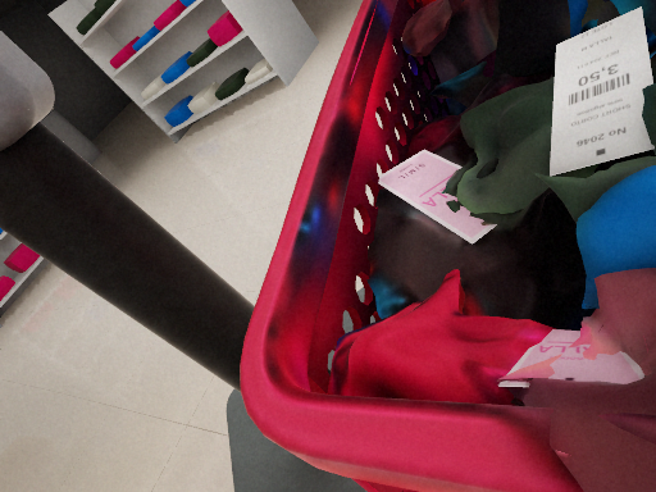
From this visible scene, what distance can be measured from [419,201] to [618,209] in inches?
5.38

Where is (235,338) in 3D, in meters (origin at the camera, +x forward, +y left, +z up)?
(0.697, 0.144, -0.144)

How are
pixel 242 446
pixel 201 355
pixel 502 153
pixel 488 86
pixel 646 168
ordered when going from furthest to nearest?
pixel 242 446
pixel 201 355
pixel 488 86
pixel 502 153
pixel 646 168

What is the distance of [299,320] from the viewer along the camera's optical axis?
206 mm

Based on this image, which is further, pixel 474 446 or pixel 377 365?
pixel 377 365

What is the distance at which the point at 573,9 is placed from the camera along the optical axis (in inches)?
11.99

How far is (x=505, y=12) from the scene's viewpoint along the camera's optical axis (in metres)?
0.345

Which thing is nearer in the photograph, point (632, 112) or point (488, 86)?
point (632, 112)

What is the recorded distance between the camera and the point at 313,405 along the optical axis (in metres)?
0.154

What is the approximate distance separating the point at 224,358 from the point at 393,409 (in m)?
0.607

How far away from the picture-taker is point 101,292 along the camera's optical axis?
60.7 centimetres

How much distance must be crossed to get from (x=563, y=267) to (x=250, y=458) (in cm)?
94.9

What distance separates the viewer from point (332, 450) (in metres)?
0.139

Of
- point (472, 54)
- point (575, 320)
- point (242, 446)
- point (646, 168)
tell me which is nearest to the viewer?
point (646, 168)

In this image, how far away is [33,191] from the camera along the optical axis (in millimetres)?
517

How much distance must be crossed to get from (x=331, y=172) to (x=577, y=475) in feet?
0.647

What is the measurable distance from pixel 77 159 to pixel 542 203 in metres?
0.552

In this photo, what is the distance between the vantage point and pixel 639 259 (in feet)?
0.507

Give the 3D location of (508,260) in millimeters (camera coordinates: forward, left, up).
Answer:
(238, -95, -8)

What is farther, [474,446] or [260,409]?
[260,409]

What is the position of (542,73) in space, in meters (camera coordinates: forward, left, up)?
(0.309, -0.148, 0.119)

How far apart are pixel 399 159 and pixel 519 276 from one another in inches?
6.02

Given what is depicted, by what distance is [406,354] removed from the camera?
0.162m
